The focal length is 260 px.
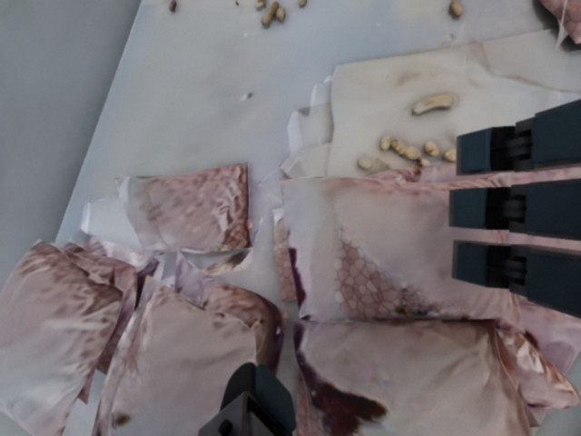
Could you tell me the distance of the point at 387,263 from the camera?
9.72 inches

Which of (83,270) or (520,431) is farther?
(83,270)

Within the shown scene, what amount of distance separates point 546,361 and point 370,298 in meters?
0.178

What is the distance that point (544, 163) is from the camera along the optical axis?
4.82 inches

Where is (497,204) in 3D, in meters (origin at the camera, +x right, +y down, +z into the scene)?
(0.118, -0.007, 0.148)

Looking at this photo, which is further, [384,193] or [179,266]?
[179,266]

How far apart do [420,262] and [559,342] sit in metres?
0.178

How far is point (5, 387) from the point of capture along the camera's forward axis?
0.333 m

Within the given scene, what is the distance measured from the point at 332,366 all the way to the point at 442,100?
1.099ft

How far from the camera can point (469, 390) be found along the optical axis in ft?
0.703

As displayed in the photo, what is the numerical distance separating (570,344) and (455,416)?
163 millimetres

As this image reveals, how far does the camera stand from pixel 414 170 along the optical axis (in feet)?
1.074

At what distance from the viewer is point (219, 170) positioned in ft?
1.317

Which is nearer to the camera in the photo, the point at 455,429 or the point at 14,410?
the point at 455,429

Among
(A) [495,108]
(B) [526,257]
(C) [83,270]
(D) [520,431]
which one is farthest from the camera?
(C) [83,270]

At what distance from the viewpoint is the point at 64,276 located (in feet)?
1.149

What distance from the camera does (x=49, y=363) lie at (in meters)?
0.326

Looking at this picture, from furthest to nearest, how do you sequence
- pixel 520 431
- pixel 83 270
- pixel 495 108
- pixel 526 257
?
pixel 83 270
pixel 495 108
pixel 520 431
pixel 526 257

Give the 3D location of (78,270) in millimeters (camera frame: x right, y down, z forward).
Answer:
(-296, 73, 363)

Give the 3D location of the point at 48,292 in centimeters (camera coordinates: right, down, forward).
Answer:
(-31.2, 9.7, 33.5)

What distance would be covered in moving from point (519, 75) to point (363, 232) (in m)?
0.280

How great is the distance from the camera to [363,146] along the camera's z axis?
1.157ft

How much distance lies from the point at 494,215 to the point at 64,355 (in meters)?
0.472
